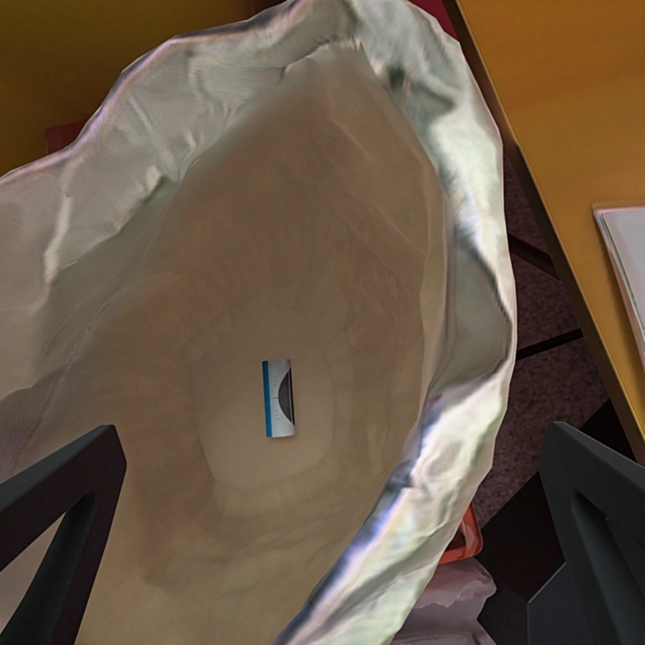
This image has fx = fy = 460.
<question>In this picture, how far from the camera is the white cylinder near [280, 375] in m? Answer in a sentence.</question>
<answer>It's 0.75 meters away.</answer>
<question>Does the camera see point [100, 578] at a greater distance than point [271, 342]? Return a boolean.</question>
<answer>false</answer>
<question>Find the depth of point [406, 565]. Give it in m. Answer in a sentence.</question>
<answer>The camera is 0.17 meters from point [406, 565].</answer>
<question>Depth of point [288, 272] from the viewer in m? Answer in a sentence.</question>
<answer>That's 0.76 meters.</answer>
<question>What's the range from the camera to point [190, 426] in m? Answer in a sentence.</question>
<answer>It's 0.76 meters away.</answer>
